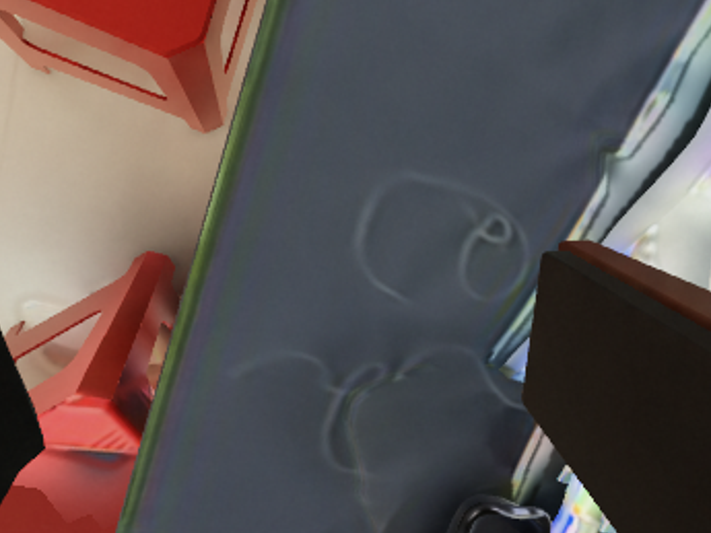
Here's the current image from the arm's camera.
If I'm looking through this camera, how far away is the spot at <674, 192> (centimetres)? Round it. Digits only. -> 22
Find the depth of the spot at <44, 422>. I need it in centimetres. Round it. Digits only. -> 45
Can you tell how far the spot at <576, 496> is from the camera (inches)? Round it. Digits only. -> 10
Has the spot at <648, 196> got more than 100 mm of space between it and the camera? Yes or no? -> yes
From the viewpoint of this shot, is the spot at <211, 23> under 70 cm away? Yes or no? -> yes
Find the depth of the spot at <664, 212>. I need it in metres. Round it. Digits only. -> 0.22
